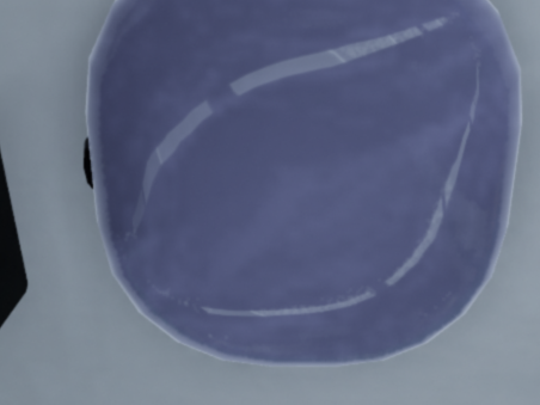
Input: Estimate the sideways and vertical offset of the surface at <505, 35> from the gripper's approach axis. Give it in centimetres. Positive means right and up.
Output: [+2.1, +1.6]
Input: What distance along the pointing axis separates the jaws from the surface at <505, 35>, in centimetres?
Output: 0.6
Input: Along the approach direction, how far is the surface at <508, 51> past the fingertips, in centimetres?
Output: 0.5
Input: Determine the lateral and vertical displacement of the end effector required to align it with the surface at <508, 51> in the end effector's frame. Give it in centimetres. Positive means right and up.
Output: [+2.1, +1.4]
